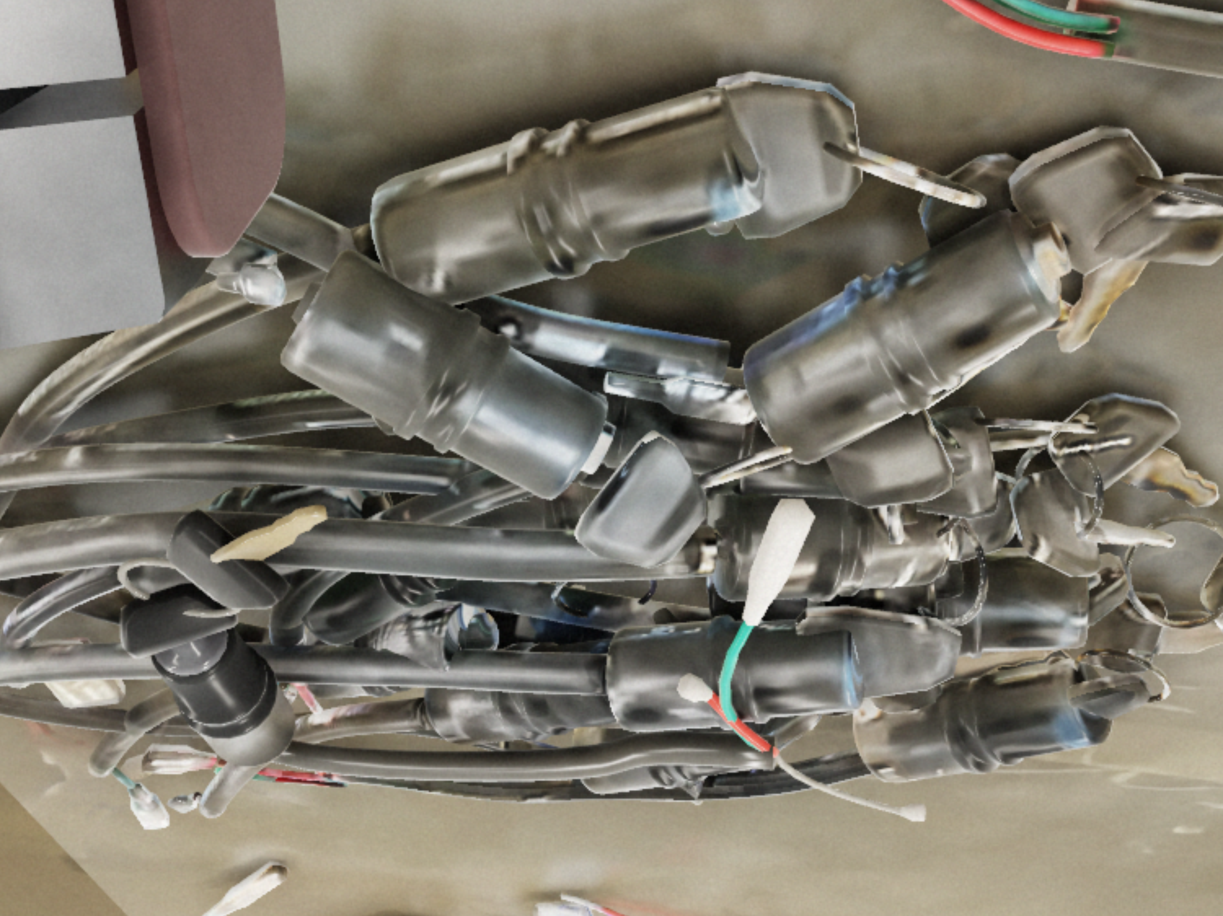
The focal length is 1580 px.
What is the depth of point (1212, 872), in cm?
58.4
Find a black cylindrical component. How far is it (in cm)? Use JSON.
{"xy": [216, 701], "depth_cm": 34.8}
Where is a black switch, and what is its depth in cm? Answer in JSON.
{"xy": [374, 362], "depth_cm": 25.9}
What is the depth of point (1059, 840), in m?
0.563
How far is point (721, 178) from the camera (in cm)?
24.3
